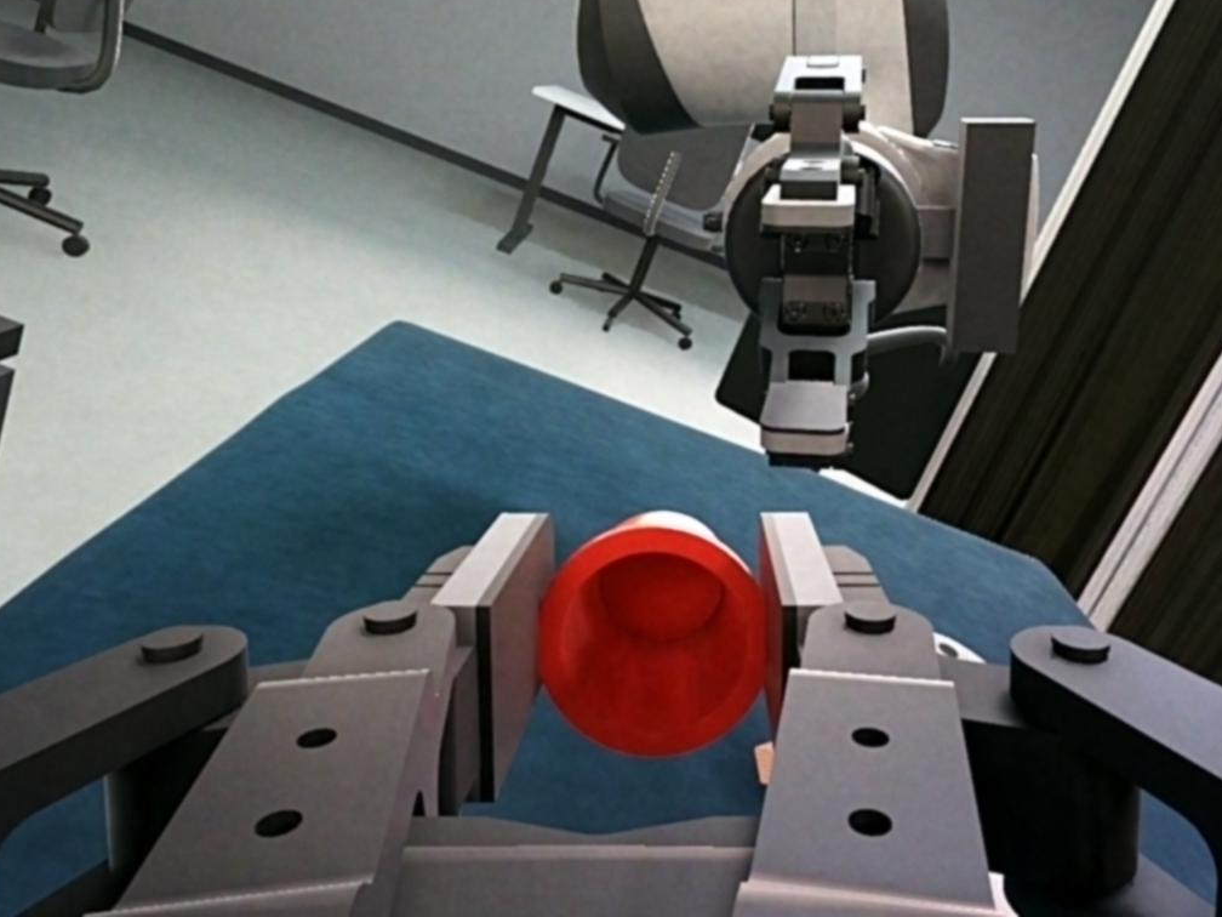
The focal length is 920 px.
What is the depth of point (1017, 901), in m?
0.084
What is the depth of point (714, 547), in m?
0.122
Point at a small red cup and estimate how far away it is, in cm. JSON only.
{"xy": [661, 653], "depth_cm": 14.5}
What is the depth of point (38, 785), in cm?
6.7
